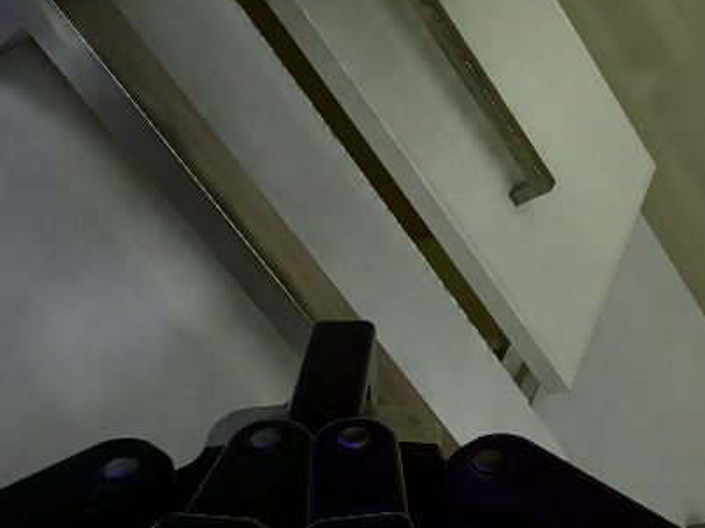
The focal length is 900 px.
Q1. the 3d offset from hand to the spot at pixel [39, 58] in hand frame
A1. 7.5cm to the left, 4.6cm up, 6.0cm forward

Q2. Give me the side offset to the spot at pixel [340, 266], measured from the fingertips.
A2. 1.3cm to the left

Q3. Depth of the spot at pixel [340, 266] from the viewer?
A3. 26.1cm

Q4. Measure the gap from the fingertips to the spot at pixel [377, 88].
A4. 40.9cm

